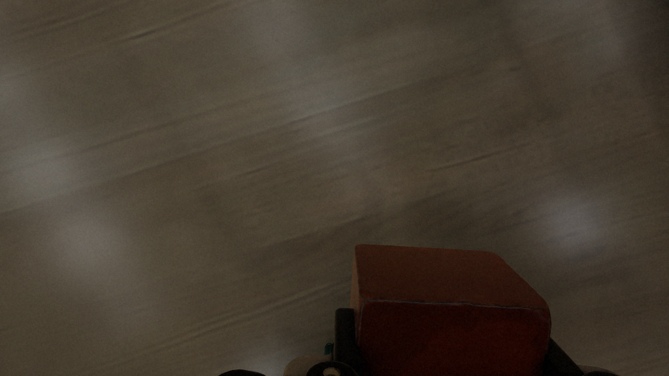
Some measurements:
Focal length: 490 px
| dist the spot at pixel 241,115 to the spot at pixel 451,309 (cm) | 13.8 |
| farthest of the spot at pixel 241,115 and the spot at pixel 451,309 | spot at pixel 241,115 |
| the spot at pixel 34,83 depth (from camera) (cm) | 22.2 |
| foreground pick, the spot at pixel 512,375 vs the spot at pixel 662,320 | spot at pixel 512,375 |
